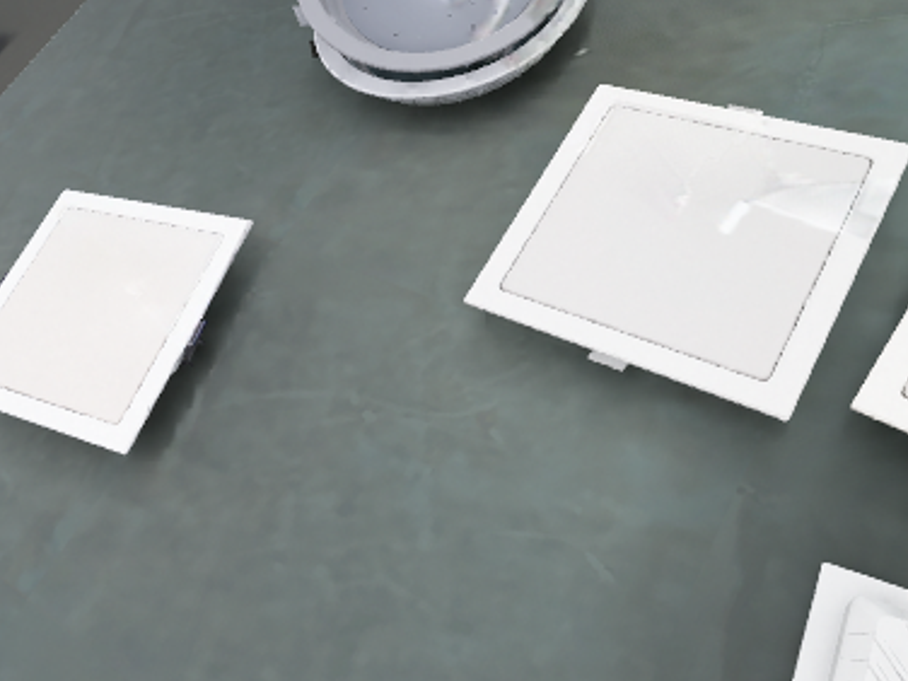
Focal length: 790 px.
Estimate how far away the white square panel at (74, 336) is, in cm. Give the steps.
True size ≈ 12.1 cm
Opposite edges: (39, 400), (140, 219)
Size in the image = √((140 − 39)² + (400 − 219)²) = 207 px
Distance = focal length × true size / size in the image = 790 × 12.1 / 207 = 46.2 cm
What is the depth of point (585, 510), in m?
0.34
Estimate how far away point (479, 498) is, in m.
0.36
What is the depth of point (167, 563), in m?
0.39
